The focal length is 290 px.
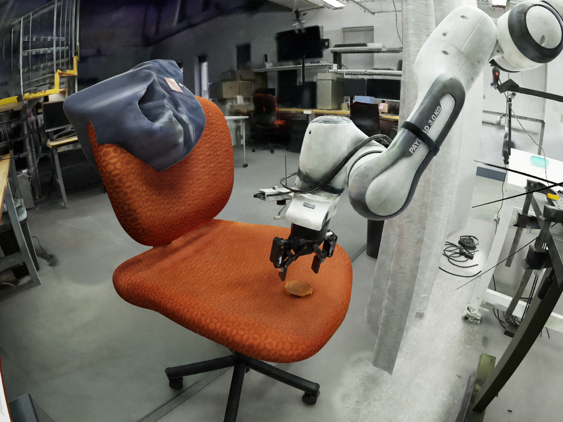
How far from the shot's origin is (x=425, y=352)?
106.8 cm

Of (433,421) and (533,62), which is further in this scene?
(433,421)

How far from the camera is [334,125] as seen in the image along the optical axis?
445 millimetres

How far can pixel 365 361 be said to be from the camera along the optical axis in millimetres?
1065

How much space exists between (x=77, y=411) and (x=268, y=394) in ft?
2.527

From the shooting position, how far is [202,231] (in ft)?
3.057

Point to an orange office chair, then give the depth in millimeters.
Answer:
[238, 272], 752 millimeters

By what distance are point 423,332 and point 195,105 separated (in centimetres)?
133.0

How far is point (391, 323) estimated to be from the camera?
0.892 meters

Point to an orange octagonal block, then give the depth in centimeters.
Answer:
(297, 291), 64.3 centimeters

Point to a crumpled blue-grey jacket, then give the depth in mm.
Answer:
[167,128], 546 mm

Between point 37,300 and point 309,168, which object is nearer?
point 309,168

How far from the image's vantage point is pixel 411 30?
62.5 cm

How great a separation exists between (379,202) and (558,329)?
1.386 m

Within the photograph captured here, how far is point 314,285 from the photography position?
68.1cm

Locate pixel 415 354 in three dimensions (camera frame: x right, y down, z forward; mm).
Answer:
(584, 627, 1066)

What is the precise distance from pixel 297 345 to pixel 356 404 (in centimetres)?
62.8

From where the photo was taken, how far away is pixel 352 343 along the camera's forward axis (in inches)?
45.96

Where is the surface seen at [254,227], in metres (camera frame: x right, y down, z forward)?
(-0.090, 0.056, 0.948)

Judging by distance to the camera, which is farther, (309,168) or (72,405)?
(72,405)
